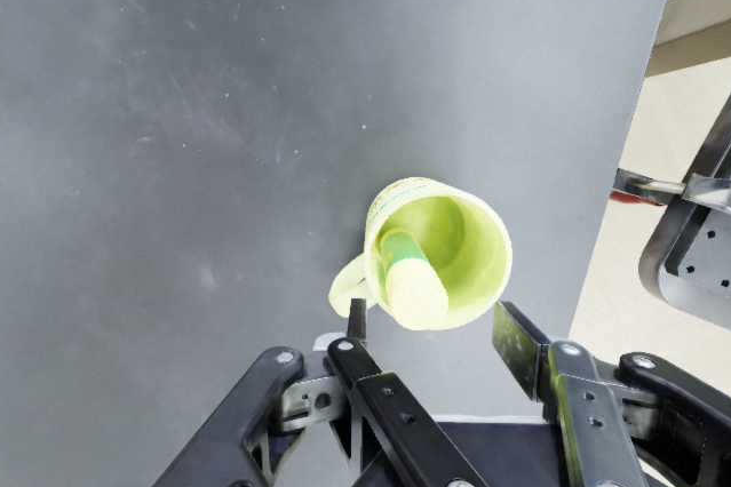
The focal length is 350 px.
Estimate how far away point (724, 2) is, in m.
0.403
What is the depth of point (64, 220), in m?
0.304
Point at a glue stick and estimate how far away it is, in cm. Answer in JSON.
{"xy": [405, 245], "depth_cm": 23.4}
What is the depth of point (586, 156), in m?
0.284
